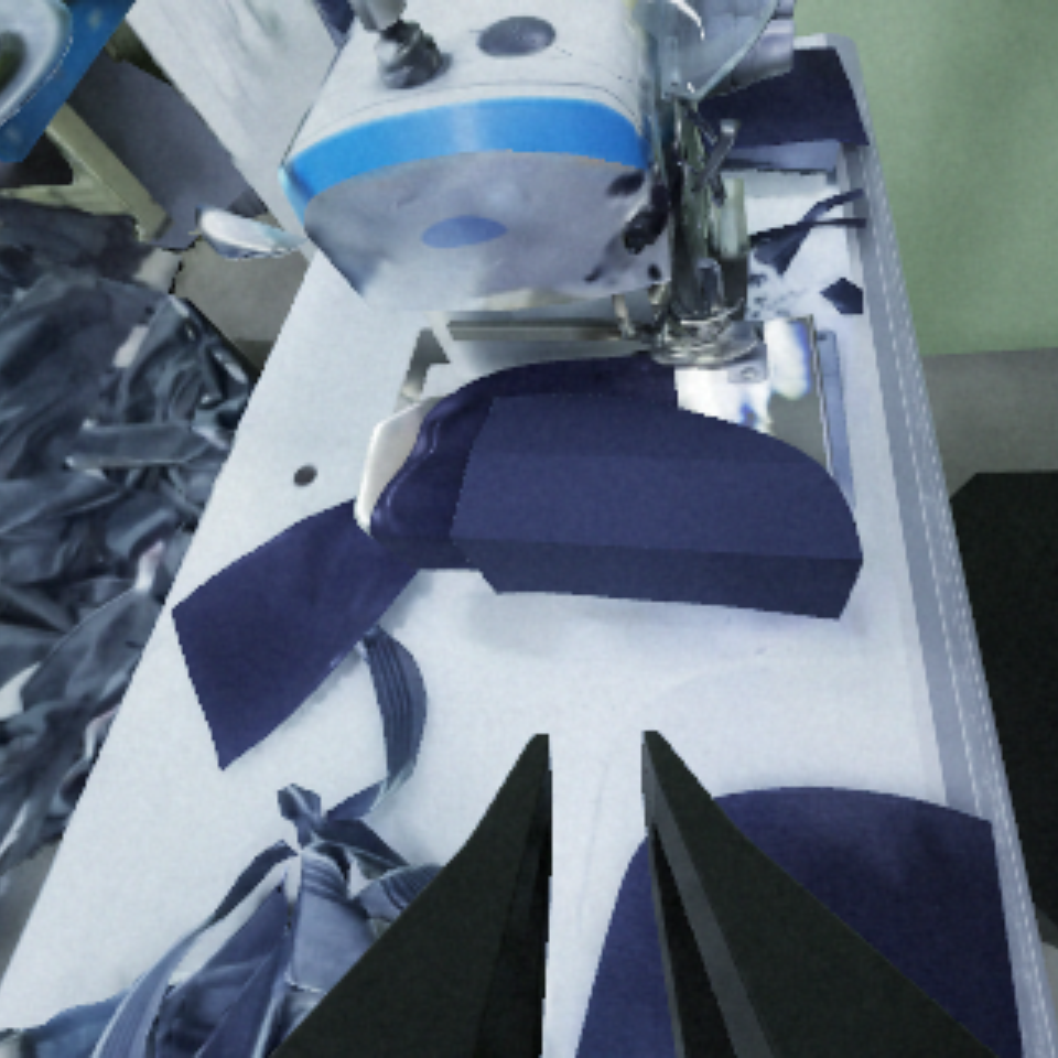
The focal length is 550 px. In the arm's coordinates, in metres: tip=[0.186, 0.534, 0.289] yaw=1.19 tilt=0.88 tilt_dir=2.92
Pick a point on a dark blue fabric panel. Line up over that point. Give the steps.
Dark blue fabric panel: at (570, 504)
Spot straight below the gripper: (666, 785)
Error right in the picture ~ -0.023 m
Error up in the picture ~ 0.105 m
Picture right, in the arm's axes = (cos(yaw), sin(yaw)) = (cos(1.19), sin(1.19)) = (0.372, 0.928)
Picture up, in the arm's axes = (-sin(yaw), cos(yaw)) = (-0.928, 0.372)
Move = error right * picture right + error up * picture up = -0.023 * (0.372, 0.928) + 0.105 * (-0.928, 0.372) = (-0.106, 0.018) m
Target = tip + move = (0.186, 0.534) + (-0.106, 0.018) = (0.080, 0.552) m
Distance to move = sqrt((-0.106)**2 + 0.018**2) = 0.108 m
Already lined up (within 0.02 m)? 0.108 >= 0.02, so no
